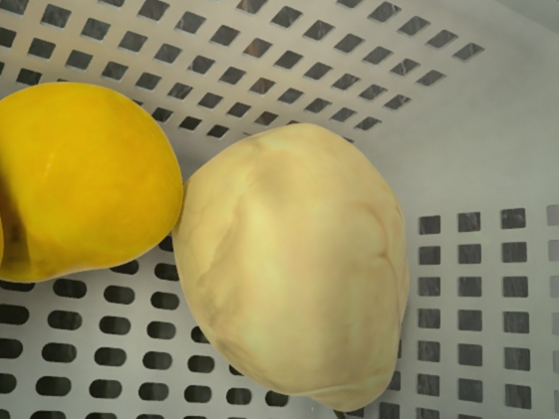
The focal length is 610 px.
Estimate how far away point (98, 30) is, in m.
0.215
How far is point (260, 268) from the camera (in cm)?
14.9
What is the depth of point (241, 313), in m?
0.153
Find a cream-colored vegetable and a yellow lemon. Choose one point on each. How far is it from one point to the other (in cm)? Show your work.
Cream-colored vegetable: pixel (300, 275), depth ≈ 14.9 cm
Yellow lemon: pixel (71, 209), depth ≈ 14.2 cm
Offset across the image ≈ 5.7 cm
Depth offset = 14.9 - 14.2 = 0.7 cm
Distance = sqrt(offset across the image^2 + depth offset^2) = sqrt(5.7^2 + 0.7^2) = 5.7 cm
